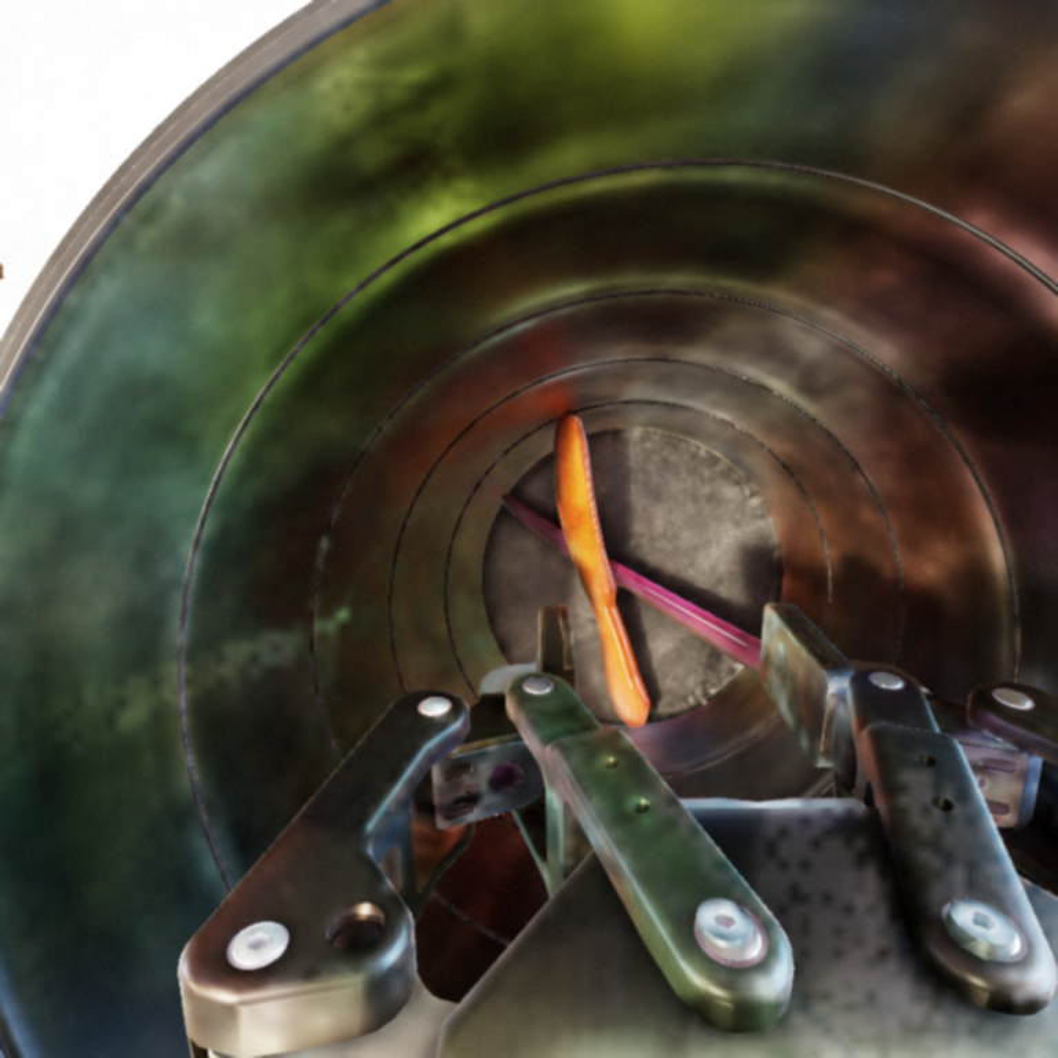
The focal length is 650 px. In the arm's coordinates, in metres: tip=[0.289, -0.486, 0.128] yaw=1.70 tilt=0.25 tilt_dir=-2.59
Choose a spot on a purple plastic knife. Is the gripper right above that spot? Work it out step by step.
Purple plastic knife: pixel (695, 621)
Going straight down, the gripper lands at: (629, 553)
Offset right in the picture ≈ 0.030 m
Offset up in the picture ≈ -0.029 m
Picture right, in the arm's axes = (cos(yaw), sin(yaw)) = (cos(1.70), sin(1.70)) = (-0.129, 0.992)
Picture up, in the arm's axes = (-sin(yaw), cos(yaw)) = (-0.992, -0.129)
Move = offset right × picture right + offset up × picture up = 0.030 × (-0.129, 0.992) + (-0.029) × (-0.992, -0.129) = (0.025, 0.034) m
New position = tip + move = (0.289, -0.486) + (0.025, 0.034) = (0.314, -0.452) m
Length of the move = √(0.025² + 0.034²) = 0.042 m
Lined up (within 0.02 m)? 0.042 ≥ 0.02, so no
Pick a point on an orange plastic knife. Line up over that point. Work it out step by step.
Orange plastic knife: pixel (573, 458)
Going straight down, the gripper lands at: (629, 553)
Offset right in the picture ≈ -0.029 m
Offset up in the picture ≈ 0.051 m
Picture right, in the arm's axes = (cos(yaw), sin(yaw)) = (cos(1.70), sin(1.70)) = (-0.129, 0.992)
Picture up, in the arm's axes = (-sin(yaw), cos(yaw)) = (-0.992, -0.129)
Move = offset right × picture right + offset up × picture up = -0.029 × (-0.129, 0.992) + 0.051 × (-0.992, -0.129) = (-0.047, -0.035) m
New position = tip + move = (0.289, -0.486) + (-0.047, -0.035) = (0.242, -0.521) m
Length of the move = √((-0.047)² + (-0.035)²) = 0.059 m
Lined up before the move (within 0.02 m)? 0.059 ≥ 0.02, so no
